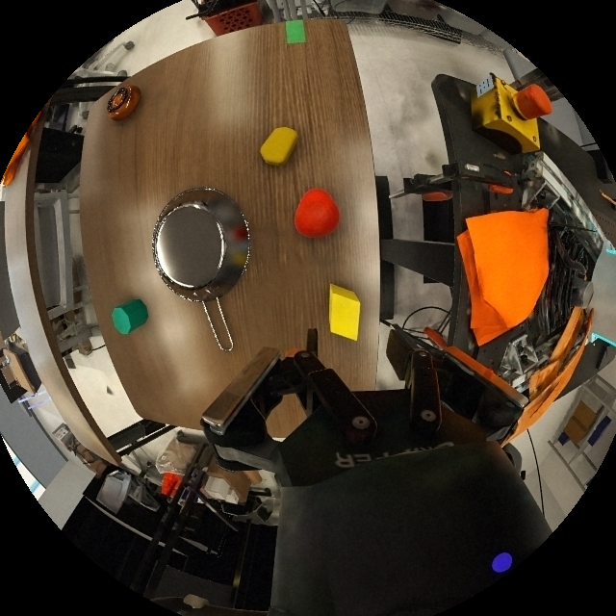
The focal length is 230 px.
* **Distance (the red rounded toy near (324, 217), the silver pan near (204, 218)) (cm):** 12.2
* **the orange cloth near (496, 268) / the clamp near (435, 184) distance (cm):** 13.1
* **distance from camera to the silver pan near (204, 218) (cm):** 20.5
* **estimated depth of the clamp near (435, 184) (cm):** 23.6
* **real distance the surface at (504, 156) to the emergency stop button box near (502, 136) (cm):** 4.1
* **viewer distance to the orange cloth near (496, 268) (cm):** 19.7
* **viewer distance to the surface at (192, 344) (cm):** 27.9
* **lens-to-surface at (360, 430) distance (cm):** 6.5
